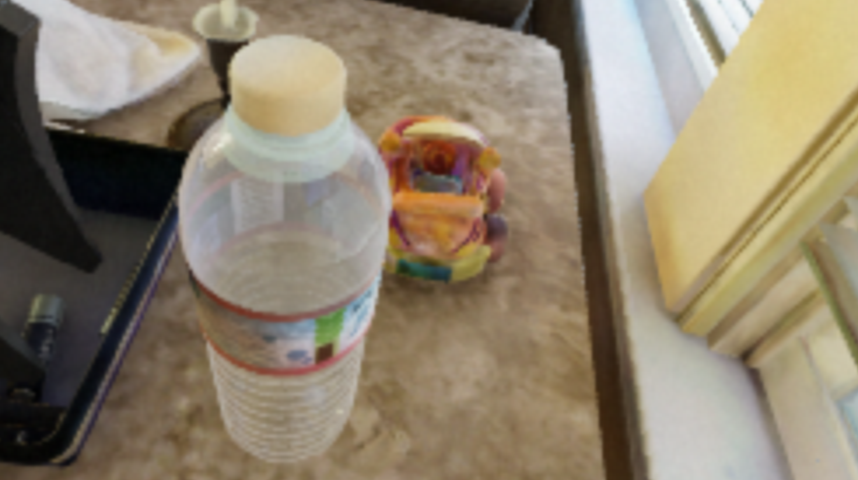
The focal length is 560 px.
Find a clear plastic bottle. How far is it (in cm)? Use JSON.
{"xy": [288, 324], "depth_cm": 16.3}
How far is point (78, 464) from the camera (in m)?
0.246
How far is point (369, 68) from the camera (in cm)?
48.7
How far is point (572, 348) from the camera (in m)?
0.323
